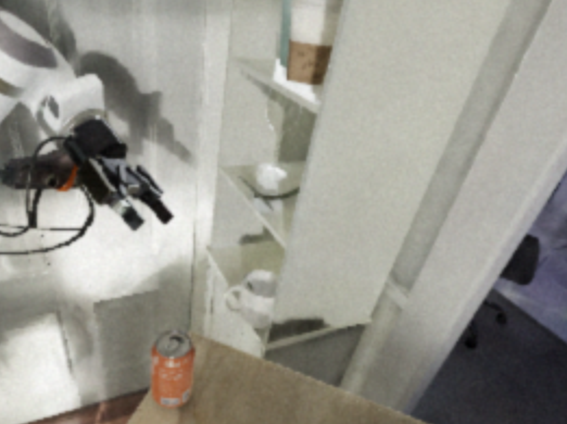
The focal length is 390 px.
**How long is the soda can? (in centimetres) No need to be exact.**
That's around 13 cm.

**To pick up the soda can, how wide is it across? (in centimetres) No need to be exact.**
Approximately 6 cm.

**I'm wondering how far the white mug at (257, 305) is from the soda can at (179, 375). (in centimetres) No need to be exact.**
Roughly 29 cm in a straight line.

